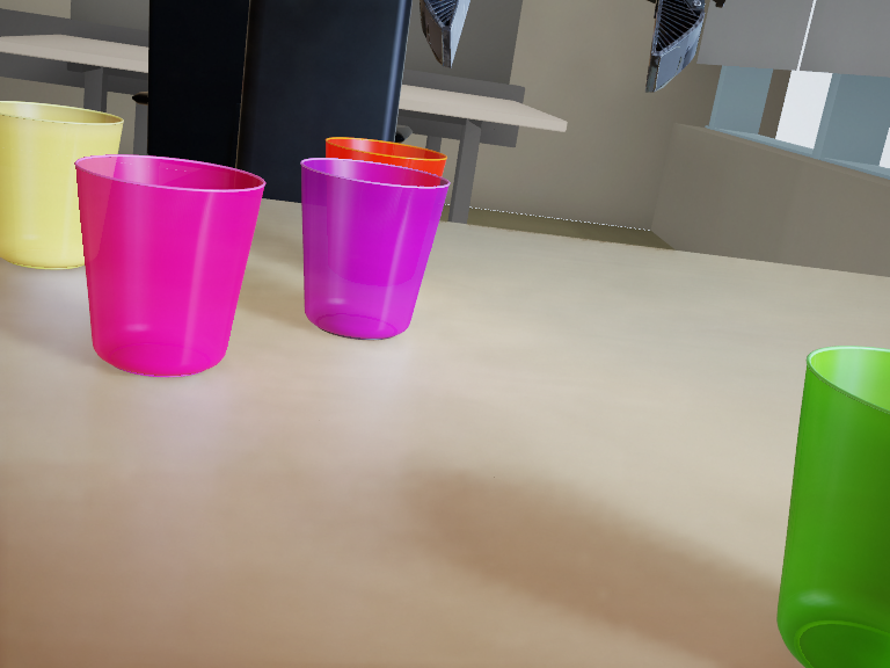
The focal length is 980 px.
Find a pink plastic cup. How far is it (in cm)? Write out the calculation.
Pixel: (204, 225)
Endpoints: (84, 258), (243, 276)
Apparent size = √((243 − 84)² + (276 − 258)²) = 160 px
Physical size ≈ 6.4 cm
Depth = focal length × physical size ÷ apparent size = 980 × 6.4 ÷ 160 = 39.2 cm
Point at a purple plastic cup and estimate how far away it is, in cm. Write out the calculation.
Pixel: (344, 245)
Endpoints: (302, 241), (428, 259)
Apparent size = √((428 − 302)² + (259 − 241)²) = 127 px
Physical size ≈ 6.5 cm
Depth = focal length × physical size ÷ apparent size = 980 × 6.5 ÷ 127 = 50.2 cm
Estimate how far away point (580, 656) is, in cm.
26.8
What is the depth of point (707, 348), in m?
0.60
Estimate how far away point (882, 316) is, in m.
0.78
